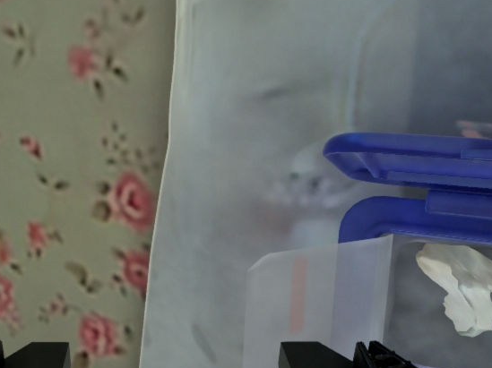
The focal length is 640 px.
the white wipe at column 464, row 290 lateral position vs fingertips:
right: 7.6 cm
point column 401, row 322 left/right of gripper:
right
point column 383, row 13 horizontal side vs hand:
right
horizontal and vertical TCP correction for point column 205, row 42:
right: 0.8 cm / up: 6.4 cm
